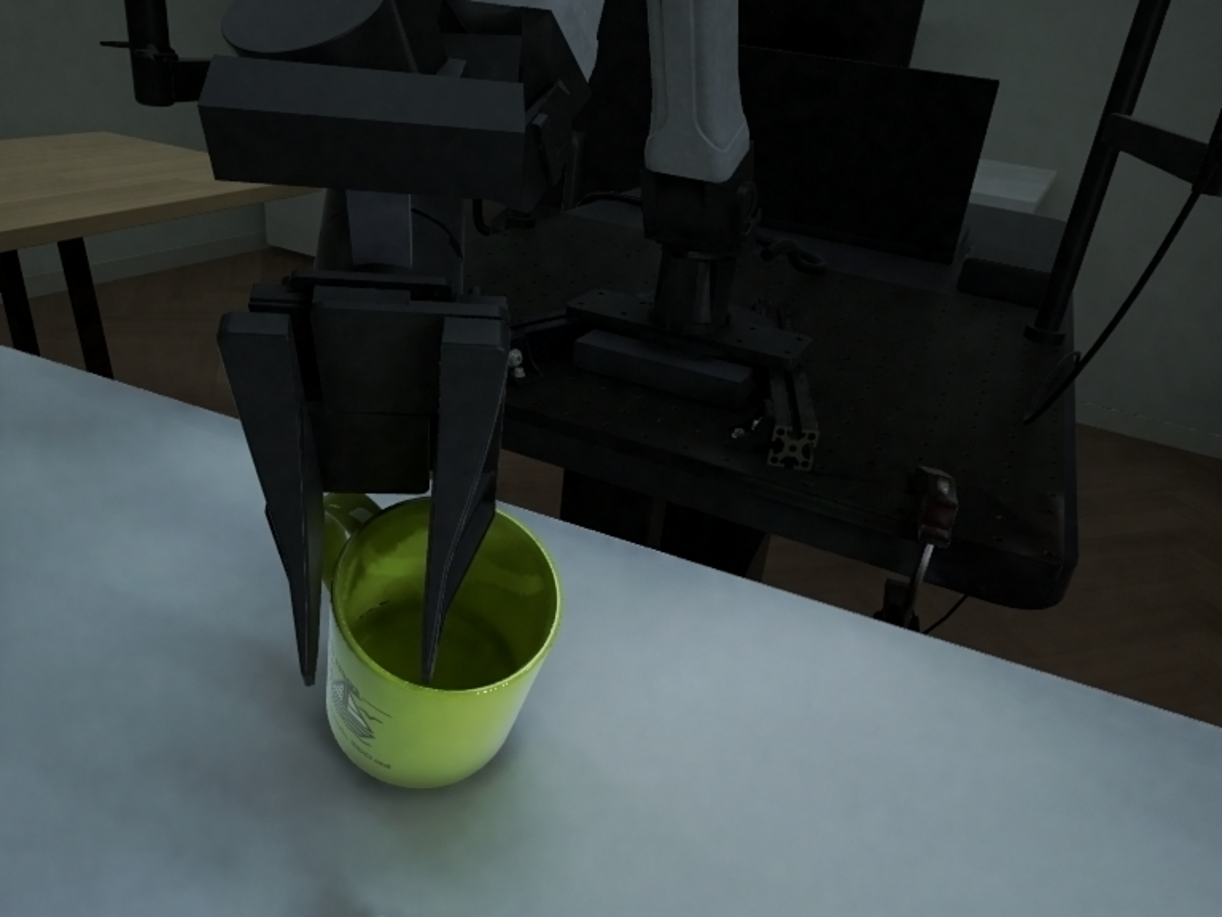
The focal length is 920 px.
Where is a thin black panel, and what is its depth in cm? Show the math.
Pixel: (863, 163)
Edges: (843, 243), (869, 62)
Size in pixels = sqrt((869 - 843)**2 + (243 - 62)**2) = 183 px
True size ~ 24.6 cm
Depth = focal length * true size / size in pixels = 920 * 24.6 / 183 = 123.7 cm
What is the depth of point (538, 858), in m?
0.363
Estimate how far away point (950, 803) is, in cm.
41.4
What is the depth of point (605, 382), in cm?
73.1
